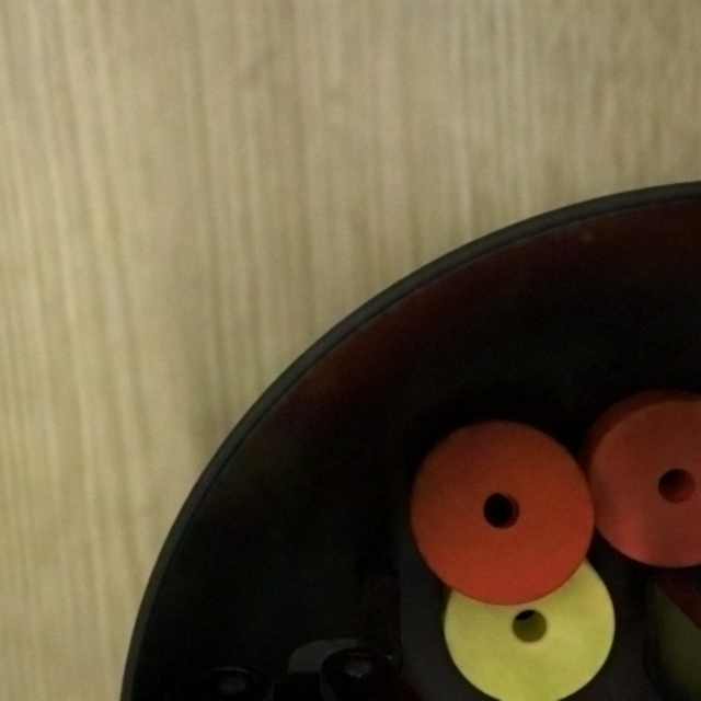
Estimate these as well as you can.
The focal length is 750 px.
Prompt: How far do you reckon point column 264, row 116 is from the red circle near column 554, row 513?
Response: 10 centimetres

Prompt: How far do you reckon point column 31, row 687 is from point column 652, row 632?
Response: 14 centimetres

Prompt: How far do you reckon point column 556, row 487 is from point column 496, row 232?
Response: 7 centimetres

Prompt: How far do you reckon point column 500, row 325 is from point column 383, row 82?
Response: 6 centimetres

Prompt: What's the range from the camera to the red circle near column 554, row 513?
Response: 15 centimetres

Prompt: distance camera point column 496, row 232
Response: 10 centimetres

